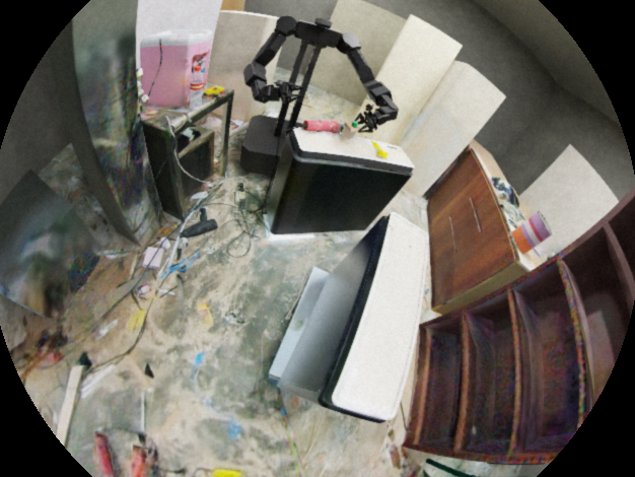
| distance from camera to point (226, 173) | 162 cm. |
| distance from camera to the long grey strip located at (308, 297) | 131 cm. |
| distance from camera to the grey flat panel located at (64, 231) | 63 cm. |
